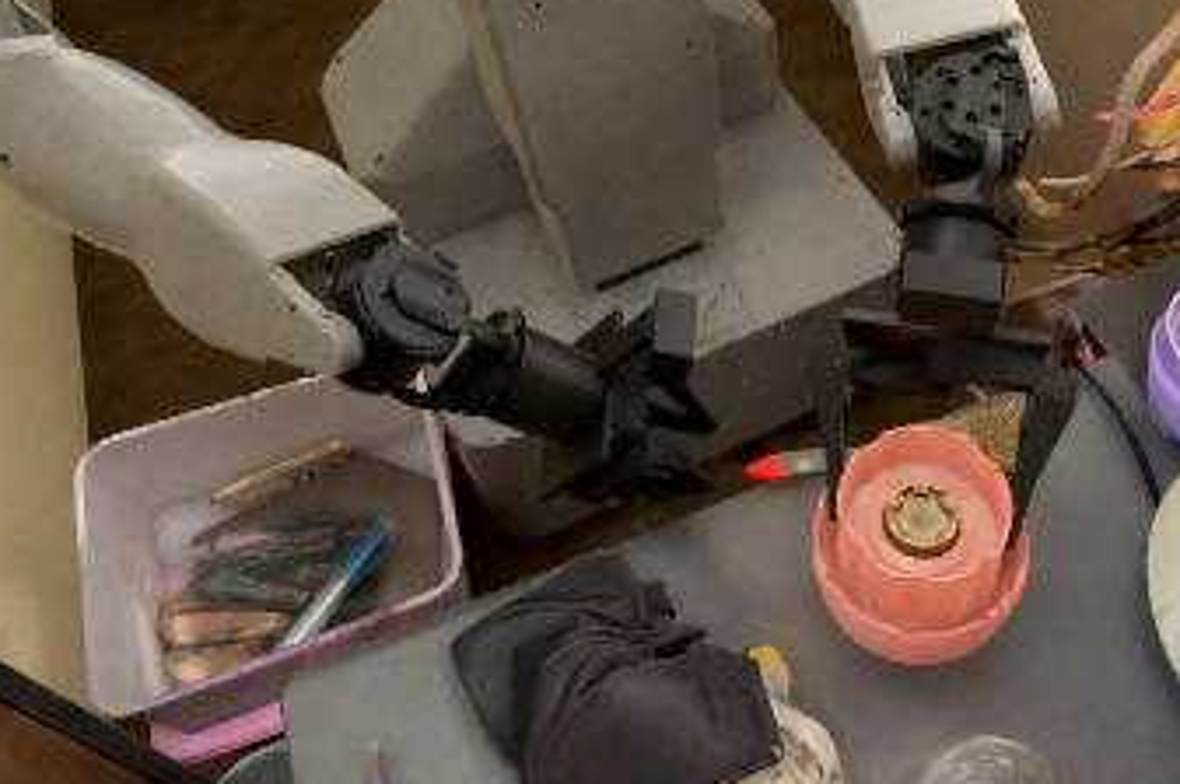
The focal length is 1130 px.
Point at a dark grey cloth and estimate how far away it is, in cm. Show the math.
Pixel: (625, 712)
Edges: (505, 769), (702, 644)
Apparent span = sqrt((702 - 505)**2 + (769 - 644)**2) = 233 px
True span ~ 12.9 cm
Depth = focal length * true span / apparent span = 1130 * 12.9 / 233 = 62.6 cm
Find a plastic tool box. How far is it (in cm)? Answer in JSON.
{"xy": [113, 484], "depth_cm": 106.1}
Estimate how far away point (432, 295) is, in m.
0.58
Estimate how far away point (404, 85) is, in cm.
115.1
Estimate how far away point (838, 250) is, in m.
1.17
